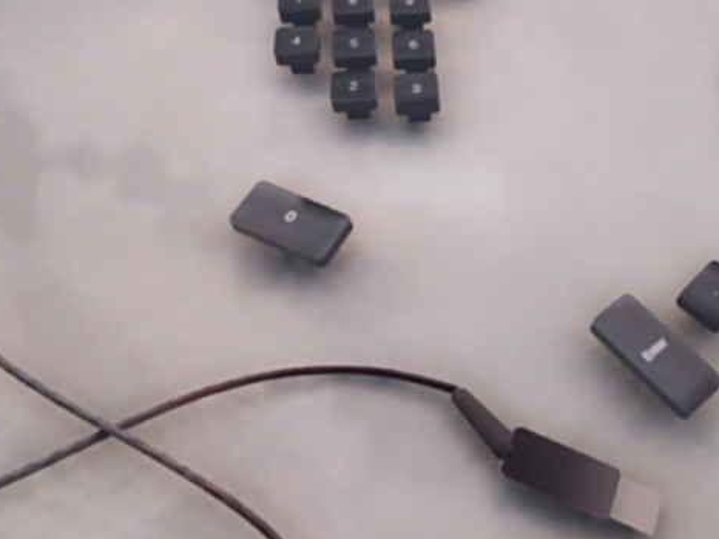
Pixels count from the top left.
what is distance of the enter keycap at column 651, row 354 to the camera
(Unit: m) Leave out the unit.
Answer:
0.154
Estimate the distance from the camera to the point at column 290, row 209. (Unit: m) Leave out the unit.
Answer:
0.203
Need to know if the point at column 687, row 352 is further from the camera than the point at column 371, row 115. (Y/N)
Answer:
N
Is the point at column 28, row 468 further away from the camera than the point at column 249, row 206? (Y/N)
Answer:
N
If I'm looking through this camera, how far away is the point at column 426, row 94 (m)? Leave out the unit.
Answer:
0.220
Tell me the distance between the camera and the point at column 400, row 13. (Unit: m) Leave out the unit.
Answer:
0.243
